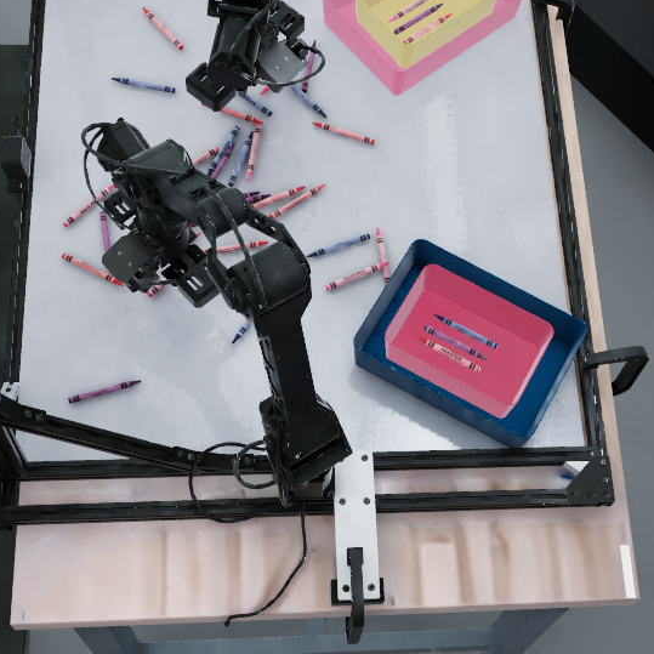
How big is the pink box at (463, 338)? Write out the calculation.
Physical size: about 19.4 cm
Edges: (401, 305), (532, 375)
Size in the image = sqrt((532 - 401)^2 + (375 - 305)^2) = 149 px
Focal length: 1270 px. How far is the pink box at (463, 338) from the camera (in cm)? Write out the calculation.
Distance from the camera = focal length * physical size / size in the image = 1270 * 19.4 / 149 = 165.4 cm
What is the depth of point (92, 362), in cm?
163.6
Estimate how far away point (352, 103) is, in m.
1.834
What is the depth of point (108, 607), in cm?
151.1
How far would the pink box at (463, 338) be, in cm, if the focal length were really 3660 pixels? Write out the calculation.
Distance from the camera = focal length * physical size / size in the image = 3660 * 19.4 / 149 = 476.5 cm
